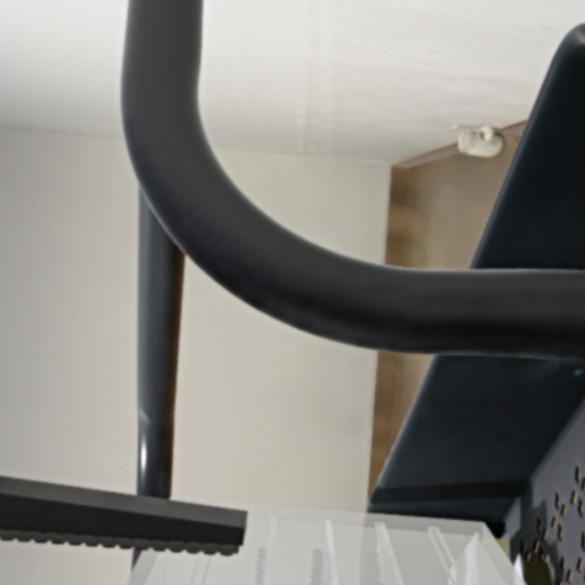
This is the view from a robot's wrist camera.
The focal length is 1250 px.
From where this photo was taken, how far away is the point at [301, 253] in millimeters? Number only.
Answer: 252
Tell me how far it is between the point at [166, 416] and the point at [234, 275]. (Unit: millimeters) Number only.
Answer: 336
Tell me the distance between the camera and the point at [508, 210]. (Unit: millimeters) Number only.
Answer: 394
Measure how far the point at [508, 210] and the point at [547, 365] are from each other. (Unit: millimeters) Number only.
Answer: 99
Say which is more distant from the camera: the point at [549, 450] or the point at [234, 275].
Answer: point at [549, 450]
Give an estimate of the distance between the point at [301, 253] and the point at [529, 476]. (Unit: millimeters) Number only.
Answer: 338
